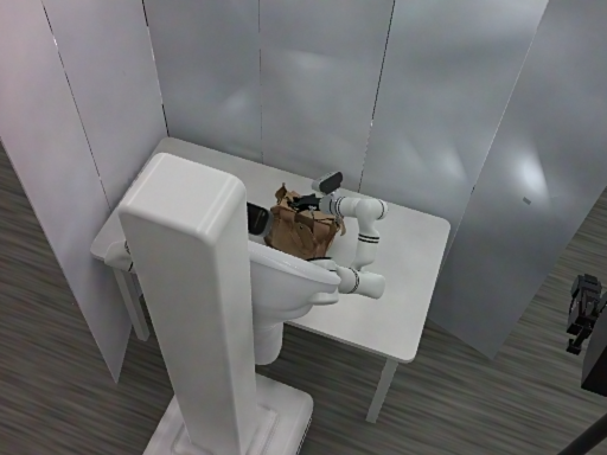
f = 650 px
How much further from the lens than pixel x=101, y=17 is pixel x=338, y=390?
Looks like 0.81 metres.

please estimate depth for pixel x=185, y=7
Roughly 2.10 metres.

Depth reading at pixel x=283, y=192?
Pixel x=283, y=192 sits about 2.25 metres away.

